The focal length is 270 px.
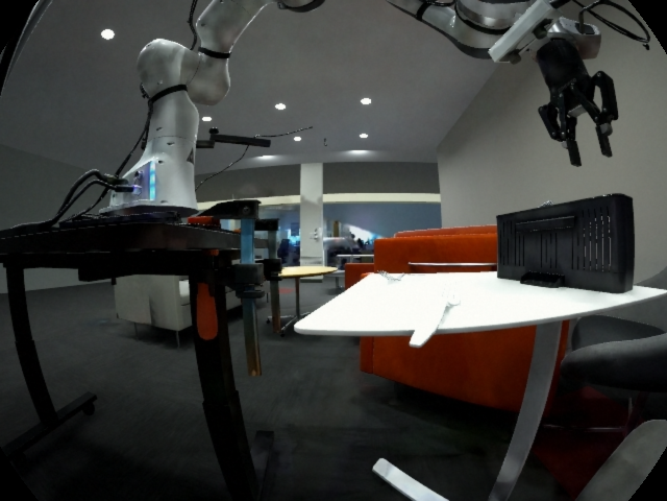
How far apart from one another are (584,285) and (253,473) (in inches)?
30.41

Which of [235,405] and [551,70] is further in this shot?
[235,405]

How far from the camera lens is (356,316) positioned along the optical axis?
0.215 m

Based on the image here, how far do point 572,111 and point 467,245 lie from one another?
621mm

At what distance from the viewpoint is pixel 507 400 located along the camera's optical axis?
2.165 feet

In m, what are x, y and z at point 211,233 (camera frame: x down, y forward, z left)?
(-0.018, 0.259, 0.128)

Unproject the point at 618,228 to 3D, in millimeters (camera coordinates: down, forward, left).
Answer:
(-25, 172, -316)

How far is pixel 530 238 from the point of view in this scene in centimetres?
32.7

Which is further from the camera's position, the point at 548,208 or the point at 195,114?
the point at 195,114

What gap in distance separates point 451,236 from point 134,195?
2.951ft

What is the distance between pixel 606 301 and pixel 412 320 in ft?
0.691

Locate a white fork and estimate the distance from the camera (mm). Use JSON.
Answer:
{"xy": [439, 309], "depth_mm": 195}

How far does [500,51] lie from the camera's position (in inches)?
9.54

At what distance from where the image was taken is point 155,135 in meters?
0.402

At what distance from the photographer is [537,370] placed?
311mm

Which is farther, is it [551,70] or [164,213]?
[164,213]

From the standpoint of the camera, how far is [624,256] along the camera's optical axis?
167mm

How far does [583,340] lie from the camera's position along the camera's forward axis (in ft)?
1.771
